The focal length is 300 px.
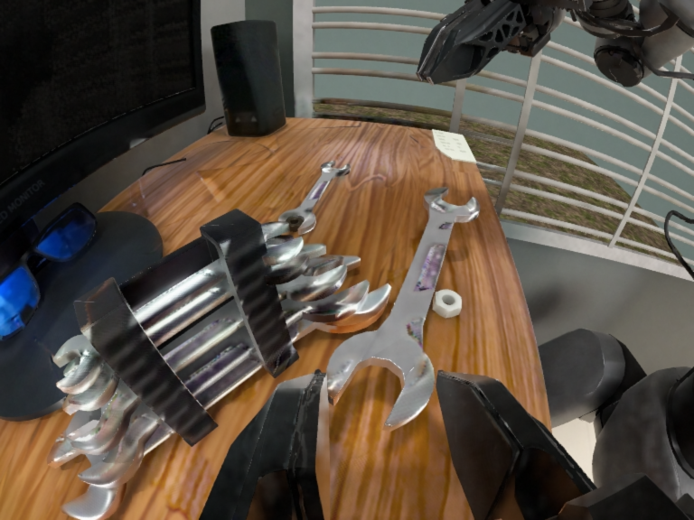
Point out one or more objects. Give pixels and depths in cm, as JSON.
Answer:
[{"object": "black speaker", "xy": [250, 61], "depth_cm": 30.9}]

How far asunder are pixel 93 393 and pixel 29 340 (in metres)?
0.122

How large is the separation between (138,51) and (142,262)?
18.4cm

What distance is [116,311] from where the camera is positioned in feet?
0.216

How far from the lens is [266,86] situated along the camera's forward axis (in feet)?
1.140

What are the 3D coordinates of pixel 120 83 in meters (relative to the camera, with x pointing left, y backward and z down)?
(0.183, -0.169, -0.143)

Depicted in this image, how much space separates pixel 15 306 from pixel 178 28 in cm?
27.8

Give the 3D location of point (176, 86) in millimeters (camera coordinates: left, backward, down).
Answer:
(170, -237, -174)

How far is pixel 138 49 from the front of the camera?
171mm

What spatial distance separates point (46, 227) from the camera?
5.66 inches

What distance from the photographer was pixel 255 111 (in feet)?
1.169

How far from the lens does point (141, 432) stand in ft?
0.276

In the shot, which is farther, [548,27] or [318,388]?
[548,27]

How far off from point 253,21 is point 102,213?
278 millimetres

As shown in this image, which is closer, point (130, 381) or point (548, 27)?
point (130, 381)

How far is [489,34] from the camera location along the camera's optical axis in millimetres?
114

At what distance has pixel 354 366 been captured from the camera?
0.307 feet
